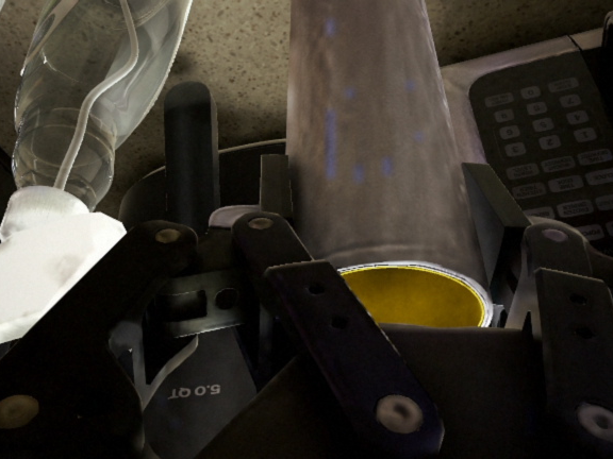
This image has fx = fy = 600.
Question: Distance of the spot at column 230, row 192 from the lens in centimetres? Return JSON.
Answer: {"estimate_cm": 47.5}

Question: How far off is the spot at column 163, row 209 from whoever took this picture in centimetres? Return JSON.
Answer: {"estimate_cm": 48.5}

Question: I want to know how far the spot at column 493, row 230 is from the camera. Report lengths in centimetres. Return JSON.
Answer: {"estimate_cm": 14.1}

